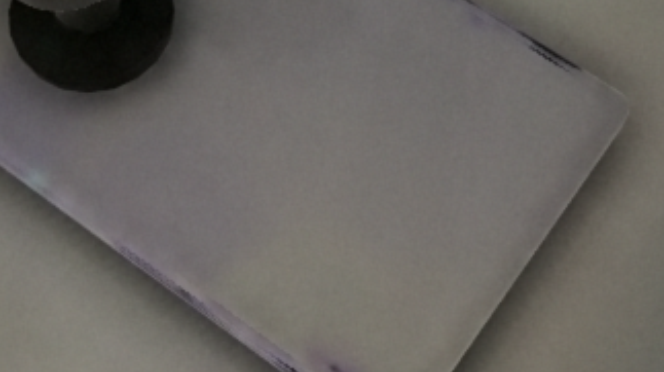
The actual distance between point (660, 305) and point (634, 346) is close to 0.006 meters.
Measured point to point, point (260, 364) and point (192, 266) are 0.015 meters apart.
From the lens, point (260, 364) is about 0.150 meters away.
